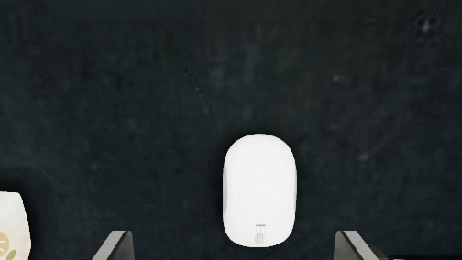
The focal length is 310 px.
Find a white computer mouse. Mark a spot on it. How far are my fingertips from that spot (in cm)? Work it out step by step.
Where the fingertips would meet: pixel (233, 242), depth ≈ 13.8 cm
White computer mouse: pixel (258, 182), depth ≈ 23.6 cm
Ahead = object depth − fingertip depth = 23.6 − 13.8 = 9.8 cm
Right of the fingertips ≈ 2.0 cm
Down from the fingertips ≈ -1.8 cm
Total distance = √(ahead² + right² + down²) = √(9.8² + 2.0² + (-1.8)²) = 10.2 cm
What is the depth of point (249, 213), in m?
0.241
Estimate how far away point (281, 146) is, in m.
0.246
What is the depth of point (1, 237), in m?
0.261
